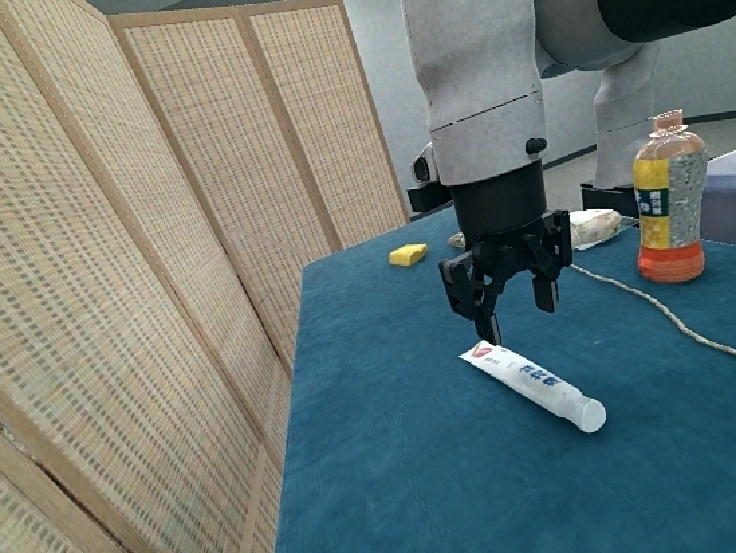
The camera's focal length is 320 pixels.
Input: Depth reading at the plastic drink bottle at pixel 664,216? (Unit: cm)
Output: 43.2
Input: How far off is the white toothpaste tube at pixel 518,379 from whoever took this picture? (Unit: cm)
Output: 36.3
Input: What is the distance between the camera and the yellow block at pixel 402,253? (Unit: cm)
Output: 87.8
Input: What's the z-distance of pixel 247,258 from the camera? (Unit: cm)
Output: 135.0
Input: If I'm looking through this camera, how far away is pixel 539,207? (Unit: cm)
Output: 26.9
Input: In this picture, how far from the camera is pixel 98,352? (Unit: cm)
Output: 51.4
